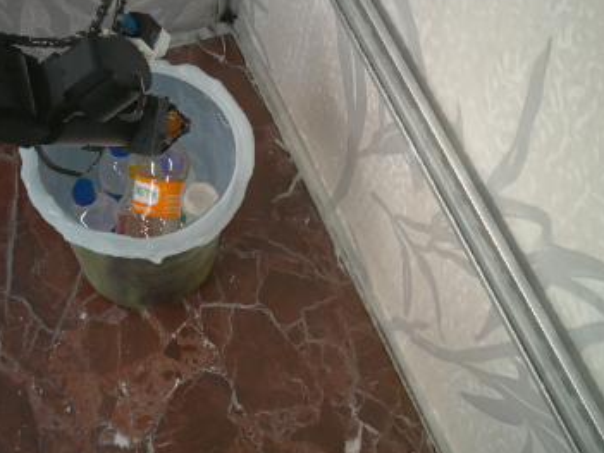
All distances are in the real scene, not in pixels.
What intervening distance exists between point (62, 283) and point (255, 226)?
274 millimetres

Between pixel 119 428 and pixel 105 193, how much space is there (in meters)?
0.30

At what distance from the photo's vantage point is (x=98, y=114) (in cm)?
79.4

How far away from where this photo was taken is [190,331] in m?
1.11

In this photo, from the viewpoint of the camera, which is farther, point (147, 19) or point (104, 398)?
point (104, 398)

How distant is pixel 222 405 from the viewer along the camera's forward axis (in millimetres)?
1076

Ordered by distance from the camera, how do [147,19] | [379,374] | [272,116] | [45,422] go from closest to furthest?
[147,19]
[45,422]
[379,374]
[272,116]

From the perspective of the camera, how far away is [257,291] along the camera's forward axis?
1.15m

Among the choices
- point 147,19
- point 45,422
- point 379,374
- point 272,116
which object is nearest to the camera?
point 147,19

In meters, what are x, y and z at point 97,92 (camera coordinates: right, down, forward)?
(-0.190, -0.125, 0.775)

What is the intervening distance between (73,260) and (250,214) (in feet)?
0.83

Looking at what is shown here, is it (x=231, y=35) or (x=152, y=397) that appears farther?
(x=231, y=35)

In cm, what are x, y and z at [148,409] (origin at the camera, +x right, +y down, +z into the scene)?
(-19.5, 23.2, 106.3)

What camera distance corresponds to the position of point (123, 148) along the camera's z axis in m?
0.90

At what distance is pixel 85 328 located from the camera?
3.601 feet

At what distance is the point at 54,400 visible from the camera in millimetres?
1054

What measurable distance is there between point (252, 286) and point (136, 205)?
24.4cm

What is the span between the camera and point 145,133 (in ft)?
2.90

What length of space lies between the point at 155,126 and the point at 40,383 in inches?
15.62

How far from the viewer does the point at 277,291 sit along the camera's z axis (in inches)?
45.32

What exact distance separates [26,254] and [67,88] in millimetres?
432

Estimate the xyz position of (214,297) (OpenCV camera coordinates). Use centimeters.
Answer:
(-12.0, 9.6, 113.7)

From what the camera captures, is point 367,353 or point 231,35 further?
point 231,35
